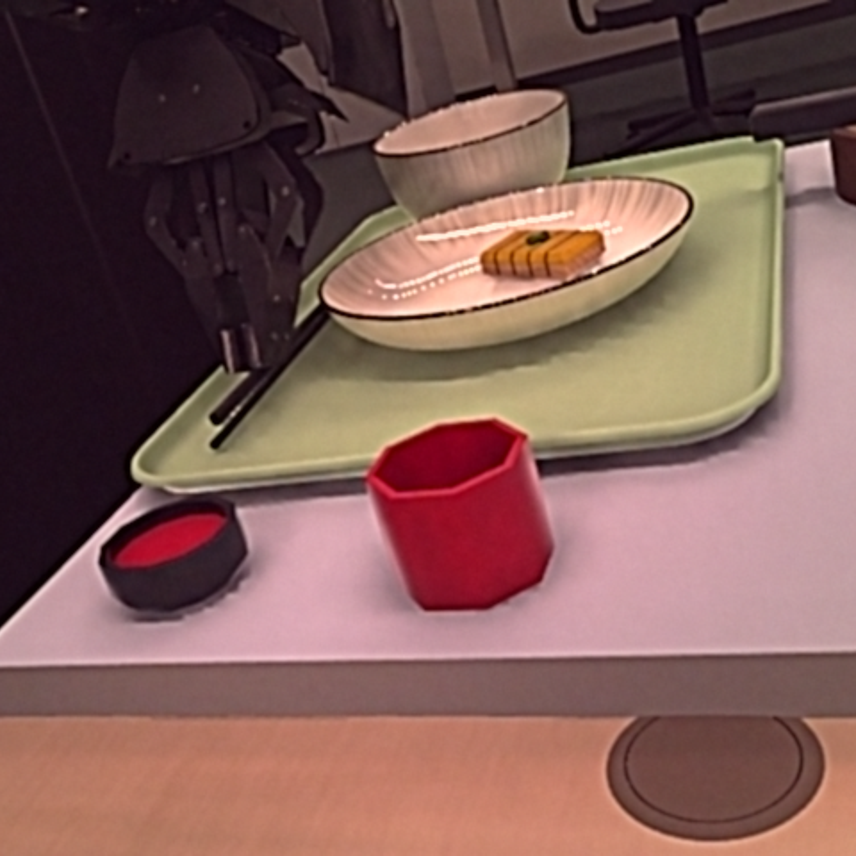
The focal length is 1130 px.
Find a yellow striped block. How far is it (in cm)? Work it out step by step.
Pixel: (505, 257)
Edges: (481, 255), (602, 255)
Size in pixels = 602 - 481 = 121 px
Actual size ≈ 6.0 cm
Depth = focal length × actual size / size in pixels = 1130 × 6.0 / 121 = 56.0 cm
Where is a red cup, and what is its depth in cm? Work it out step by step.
Pixel: (468, 532)
Edges: (383, 540), (541, 492)
Size in pixels = √((541 - 383)² + (540 - 492)²) = 165 px
Actual size ≈ 5.0 cm
Depth = focal length × actual size / size in pixels = 1130 × 5.0 / 165 = 34.2 cm
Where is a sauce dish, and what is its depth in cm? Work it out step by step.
Pixel: (154, 557)
Edges: (105, 579), (245, 532)
Size in pixels = √((245 - 105)² + (579 - 532)²) = 148 px
Actual size ≈ 5.0 cm
Depth = focal length × actual size / size in pixels = 1130 × 5.0 / 148 = 38.2 cm
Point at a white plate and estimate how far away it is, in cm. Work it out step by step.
Pixel: (446, 298)
Edges: (330, 311), (689, 222)
Size in pixels = √((689 - 330)² + (311 - 222)²) = 370 px
Actual size ≈ 17.3 cm
Depth = focal length × actual size / size in pixels = 1130 × 17.3 / 370 = 52.8 cm
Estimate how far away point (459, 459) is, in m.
0.363
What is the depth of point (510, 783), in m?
0.295
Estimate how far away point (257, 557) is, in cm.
40.4
